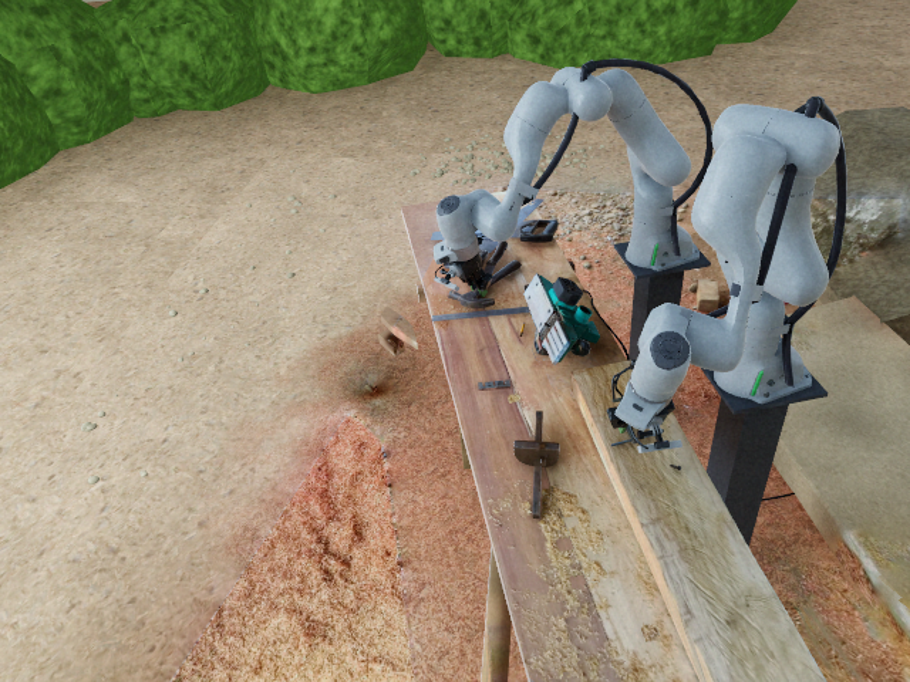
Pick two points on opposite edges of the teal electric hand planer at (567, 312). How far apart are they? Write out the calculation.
True size ≈ 15.1 cm
Opposite edges: (533, 322), (587, 307)
Apparent size = √((587 - 533)² + (322 - 307)²) = 56 px
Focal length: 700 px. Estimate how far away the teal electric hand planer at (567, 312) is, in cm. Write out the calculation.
Distance from the camera = focal length · true size / apparent size = 700 · 15.1 / 56 = 188.8 cm
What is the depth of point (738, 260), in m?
1.244
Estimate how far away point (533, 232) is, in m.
2.388
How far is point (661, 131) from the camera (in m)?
1.898
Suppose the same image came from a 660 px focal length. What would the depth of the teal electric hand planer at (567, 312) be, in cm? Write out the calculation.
Distance from the camera = focal length · true size / apparent size = 660 · 15.1 / 56 = 178.0 cm
